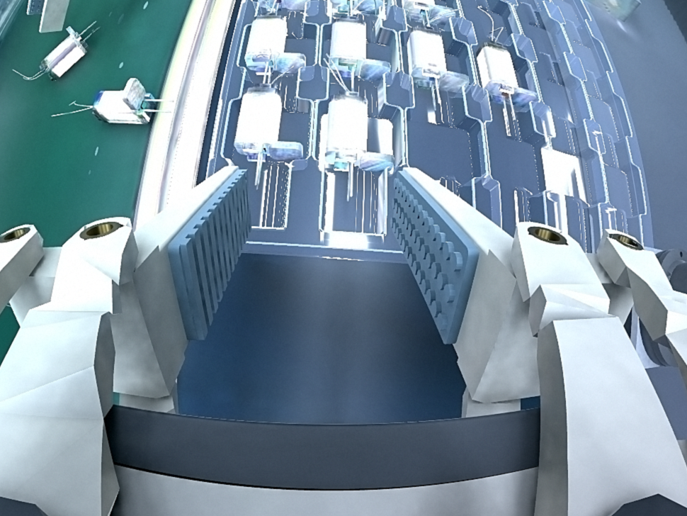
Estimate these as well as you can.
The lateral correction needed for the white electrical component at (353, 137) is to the right.
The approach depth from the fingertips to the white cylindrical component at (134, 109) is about 132 mm.
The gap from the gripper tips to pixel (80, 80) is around 295 mm.
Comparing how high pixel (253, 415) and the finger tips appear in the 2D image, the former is lower.
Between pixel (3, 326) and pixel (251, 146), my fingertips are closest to pixel (251, 146).
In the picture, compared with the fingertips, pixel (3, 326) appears lower.
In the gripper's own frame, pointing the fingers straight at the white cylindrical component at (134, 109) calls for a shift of 128 mm left and 28 mm up.
